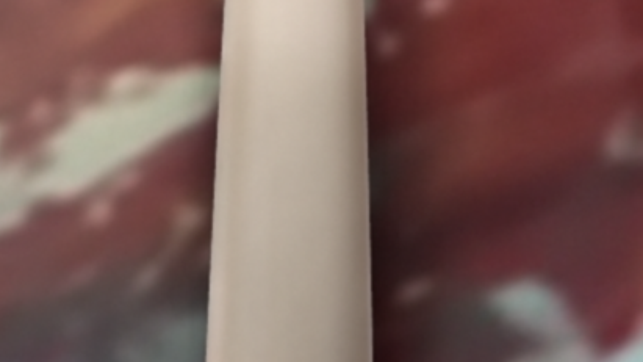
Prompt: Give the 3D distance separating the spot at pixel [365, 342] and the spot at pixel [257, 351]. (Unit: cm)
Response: ~1.4 cm

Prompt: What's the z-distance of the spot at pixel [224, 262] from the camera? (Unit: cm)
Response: It's about 11.7 cm away.

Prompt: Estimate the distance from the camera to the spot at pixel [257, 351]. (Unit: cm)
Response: It's roughly 11.2 cm from the lens.

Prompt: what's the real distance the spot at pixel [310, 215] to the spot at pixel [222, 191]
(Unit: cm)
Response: About 1.1 cm, straight-line.

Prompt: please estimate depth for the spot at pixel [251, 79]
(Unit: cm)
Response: The depth is 12.1 cm.

